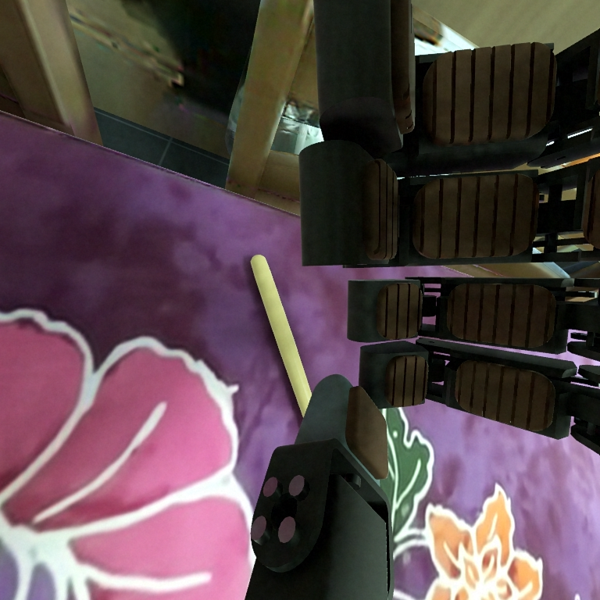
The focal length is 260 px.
Is distance camera to the tan brush at column 283, row 330 smaller than 33 cm?

Yes

What is the distance between the camera and point column 562, row 414, in cm? Tell me briefly.

Estimated at 7.6 cm.

For this image, determine the depth of point column 375, row 94. (Unit: cm) Tell me briefly.

About 3.7 cm from the camera.

how far away is point column 39, row 37 from the camera in this shot
(Unit: cm) Tell me briefly.

Depth: 12.8 cm.

Which object, point column 390, row 399 or point column 598, row 15, has more distance to the camera? Answer in a sentence.

The more distant is point column 598, row 15.

How far from the camera would you say point column 226, row 65 is, in cm? Tell me briefly.

Looks like 84.6 cm.

Check whether the distance from the camera to point column 106, row 44 is below 40 cm.

No

Roughly how far is the tan brush at column 283, row 330 from point column 598, row 15 in the actual scene, in cm? Tell me briefly.

Around 119.5 cm, point to point.

